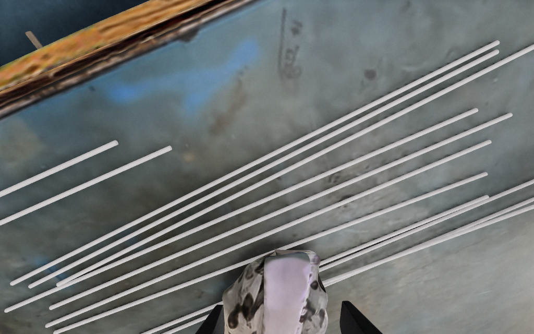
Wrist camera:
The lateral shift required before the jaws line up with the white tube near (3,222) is 0.141 meters left.
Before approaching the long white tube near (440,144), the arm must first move 0.098 meters right and 0.063 meters up.
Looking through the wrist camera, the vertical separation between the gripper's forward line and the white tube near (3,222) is 0.031 meters up.
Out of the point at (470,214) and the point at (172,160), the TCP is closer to the point at (172,160).
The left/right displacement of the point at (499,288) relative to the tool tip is 0.220 meters right.
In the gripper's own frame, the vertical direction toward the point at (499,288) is down.
